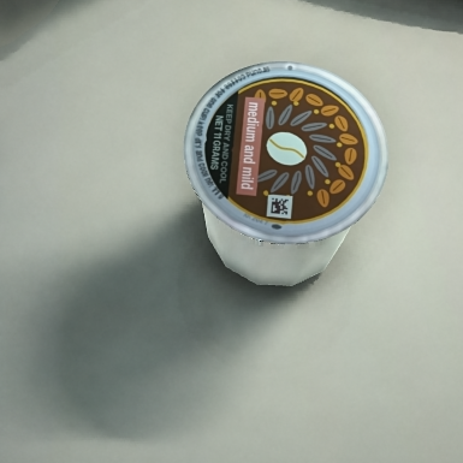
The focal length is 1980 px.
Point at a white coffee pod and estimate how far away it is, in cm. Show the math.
Location: (280, 165)
Edges: (215, 247), (342, 78)
Apparent size = sqrt((342 - 215)^2 + (247 - 78)^2) = 211 px
Actual size ≈ 5.4 cm
Depth = focal length * actual size / apparent size = 1980 * 5.4 / 211 = 50.7 cm
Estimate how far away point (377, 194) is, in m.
0.481
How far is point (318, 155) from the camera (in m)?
0.483
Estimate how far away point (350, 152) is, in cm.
48.5
